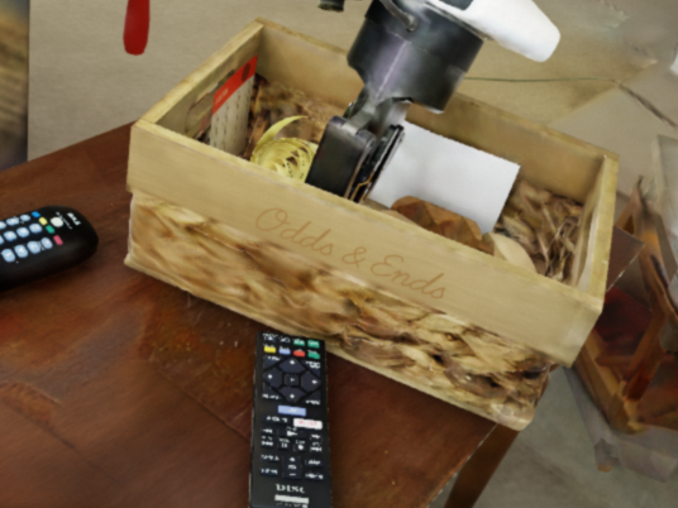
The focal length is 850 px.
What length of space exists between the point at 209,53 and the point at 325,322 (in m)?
1.542

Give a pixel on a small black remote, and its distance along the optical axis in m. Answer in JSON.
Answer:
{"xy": [300, 370], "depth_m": 0.532}

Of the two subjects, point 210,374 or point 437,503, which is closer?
point 210,374

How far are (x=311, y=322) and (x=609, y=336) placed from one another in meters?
1.033

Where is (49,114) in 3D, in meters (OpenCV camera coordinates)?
(-0.556, -0.270, 1.663)

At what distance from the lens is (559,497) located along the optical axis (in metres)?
1.262

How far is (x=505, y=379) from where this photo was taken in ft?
1.760

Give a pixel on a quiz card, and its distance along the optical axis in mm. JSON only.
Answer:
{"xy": [229, 125], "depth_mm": 659}

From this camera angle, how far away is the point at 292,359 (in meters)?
0.537

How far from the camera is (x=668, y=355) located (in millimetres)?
1468

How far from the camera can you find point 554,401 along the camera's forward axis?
140.6 cm

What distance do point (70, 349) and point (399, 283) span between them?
0.671 ft

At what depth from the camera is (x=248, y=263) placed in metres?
0.553

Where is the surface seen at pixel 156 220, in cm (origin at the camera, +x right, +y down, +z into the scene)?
(-11.7, -2.2, 55.4)

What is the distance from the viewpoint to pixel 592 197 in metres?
0.614

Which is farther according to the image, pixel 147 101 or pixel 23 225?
pixel 147 101

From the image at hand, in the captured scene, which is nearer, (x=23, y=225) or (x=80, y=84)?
(x=23, y=225)

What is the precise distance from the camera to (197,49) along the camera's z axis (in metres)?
1.982

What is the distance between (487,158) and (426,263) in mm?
182
